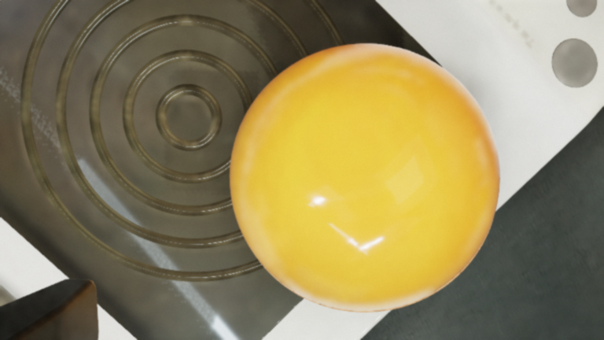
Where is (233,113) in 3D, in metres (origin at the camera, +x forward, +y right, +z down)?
(0.194, -0.018, -0.015)

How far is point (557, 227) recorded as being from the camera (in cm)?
22.9

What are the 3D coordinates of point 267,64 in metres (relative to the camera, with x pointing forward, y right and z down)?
(0.190, -0.009, -0.028)

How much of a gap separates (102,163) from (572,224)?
145mm

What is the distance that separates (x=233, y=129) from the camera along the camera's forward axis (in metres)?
0.19

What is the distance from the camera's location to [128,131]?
0.641 feet

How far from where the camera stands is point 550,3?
189mm

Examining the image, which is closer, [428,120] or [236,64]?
[428,120]

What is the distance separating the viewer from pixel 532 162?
192mm

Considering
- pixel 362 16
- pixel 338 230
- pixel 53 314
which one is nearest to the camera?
pixel 53 314

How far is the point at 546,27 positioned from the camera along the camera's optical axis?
189 millimetres

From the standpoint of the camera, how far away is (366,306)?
15.2 centimetres

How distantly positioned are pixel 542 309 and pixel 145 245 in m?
0.13

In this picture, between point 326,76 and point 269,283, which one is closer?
point 326,76

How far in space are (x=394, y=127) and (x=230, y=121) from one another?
0.211 feet

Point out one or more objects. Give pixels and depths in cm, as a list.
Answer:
- orange (386,142): 14.1 cm

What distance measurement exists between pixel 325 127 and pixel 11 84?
0.10 meters

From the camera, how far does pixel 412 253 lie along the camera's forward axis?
0.14m
